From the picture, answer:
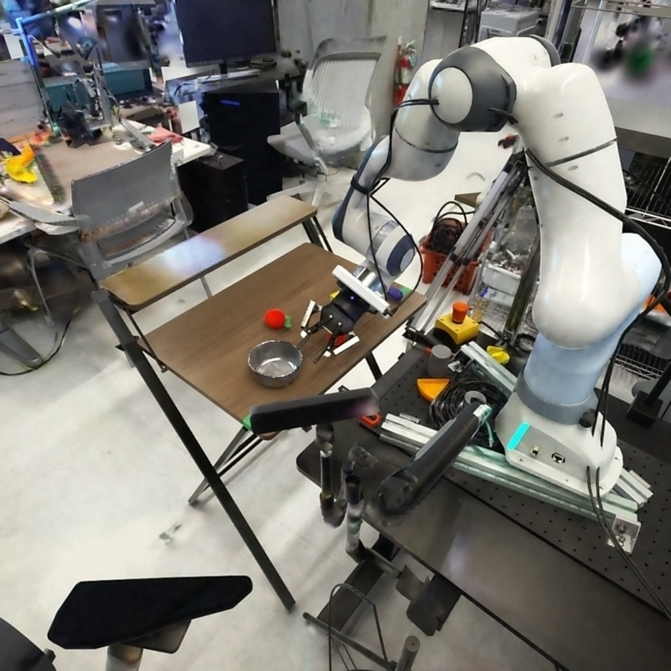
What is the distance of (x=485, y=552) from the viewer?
2.790 ft

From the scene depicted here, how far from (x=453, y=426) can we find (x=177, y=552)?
3.471 feet

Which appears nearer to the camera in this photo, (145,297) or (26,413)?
(145,297)

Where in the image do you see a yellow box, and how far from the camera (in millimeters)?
(462,331), 1192 millimeters

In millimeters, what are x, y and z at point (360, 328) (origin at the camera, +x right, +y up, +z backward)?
(64, 17, -1282)

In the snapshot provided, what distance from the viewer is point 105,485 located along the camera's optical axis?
1.716 metres

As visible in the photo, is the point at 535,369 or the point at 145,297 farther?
the point at 145,297

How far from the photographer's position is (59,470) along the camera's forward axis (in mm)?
1756

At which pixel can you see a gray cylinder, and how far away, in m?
(442, 359), 1.097 m

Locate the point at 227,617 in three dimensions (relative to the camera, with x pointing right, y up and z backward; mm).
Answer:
(-302, -787, -1414)

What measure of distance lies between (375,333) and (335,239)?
180.5 centimetres

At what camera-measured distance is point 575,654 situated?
74.0 cm

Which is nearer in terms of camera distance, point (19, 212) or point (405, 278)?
point (19, 212)

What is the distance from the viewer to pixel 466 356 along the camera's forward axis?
1141 millimetres

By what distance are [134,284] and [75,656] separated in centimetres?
99.9

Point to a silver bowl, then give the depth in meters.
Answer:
[275, 362], 1.179 meters

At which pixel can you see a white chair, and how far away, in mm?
(318,155), 2770 mm

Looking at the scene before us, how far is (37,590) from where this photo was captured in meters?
1.457

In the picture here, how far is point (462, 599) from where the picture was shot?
1.468m

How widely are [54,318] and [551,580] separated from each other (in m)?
2.327

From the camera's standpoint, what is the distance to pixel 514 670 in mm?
1335
